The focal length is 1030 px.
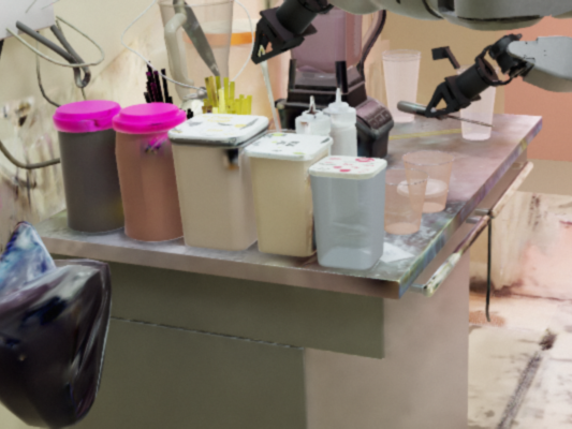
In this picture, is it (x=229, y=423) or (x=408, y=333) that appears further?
(x=408, y=333)

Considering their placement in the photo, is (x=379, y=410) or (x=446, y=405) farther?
(x=446, y=405)

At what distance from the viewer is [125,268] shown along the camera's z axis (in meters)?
1.818

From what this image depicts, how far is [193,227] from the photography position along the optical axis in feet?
5.708

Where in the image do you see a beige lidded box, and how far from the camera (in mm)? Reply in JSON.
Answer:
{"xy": [230, 206], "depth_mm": 1697}

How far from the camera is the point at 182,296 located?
1783 mm

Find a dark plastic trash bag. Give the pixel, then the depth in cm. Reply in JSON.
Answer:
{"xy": [40, 366], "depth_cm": 150.2}

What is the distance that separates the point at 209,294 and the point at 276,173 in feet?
0.840

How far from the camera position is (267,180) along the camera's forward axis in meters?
1.661

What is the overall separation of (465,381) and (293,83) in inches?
42.08

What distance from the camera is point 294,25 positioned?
1.709m

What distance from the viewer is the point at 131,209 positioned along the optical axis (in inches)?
70.19

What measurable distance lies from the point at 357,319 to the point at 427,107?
0.696m

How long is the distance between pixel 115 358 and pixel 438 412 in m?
0.976

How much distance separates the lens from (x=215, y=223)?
1720 millimetres

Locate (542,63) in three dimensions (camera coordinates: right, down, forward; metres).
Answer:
(0.508, -0.298, 2.043)

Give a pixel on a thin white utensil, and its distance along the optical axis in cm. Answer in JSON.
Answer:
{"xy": [264, 69], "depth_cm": 179.4}

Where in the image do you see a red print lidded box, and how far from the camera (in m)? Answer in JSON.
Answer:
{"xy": [351, 242], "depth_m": 1.605}

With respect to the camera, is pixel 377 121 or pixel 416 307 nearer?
pixel 416 307

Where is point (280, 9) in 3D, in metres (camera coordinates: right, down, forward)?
(-0.009, -0.341, 1.715)

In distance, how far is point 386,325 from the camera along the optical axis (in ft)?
5.413
